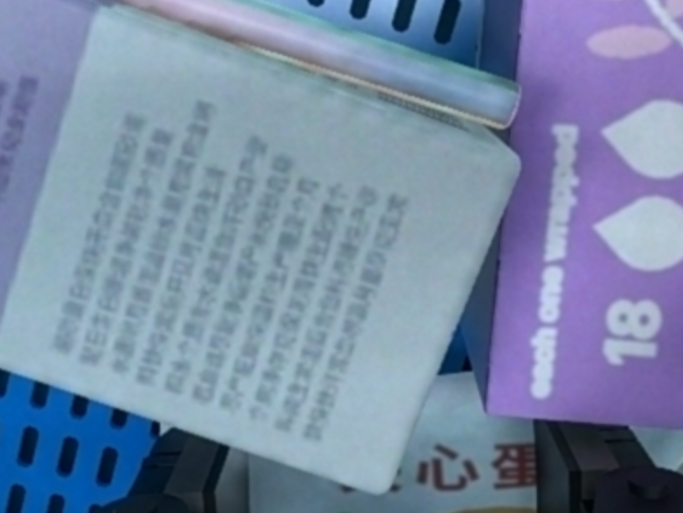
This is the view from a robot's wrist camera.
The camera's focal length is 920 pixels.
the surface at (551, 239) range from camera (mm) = 115
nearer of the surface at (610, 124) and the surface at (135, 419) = surface at (610, 124)
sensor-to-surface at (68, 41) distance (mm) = 95
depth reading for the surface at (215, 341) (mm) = 101
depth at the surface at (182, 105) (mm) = 97
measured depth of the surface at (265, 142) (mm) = 97
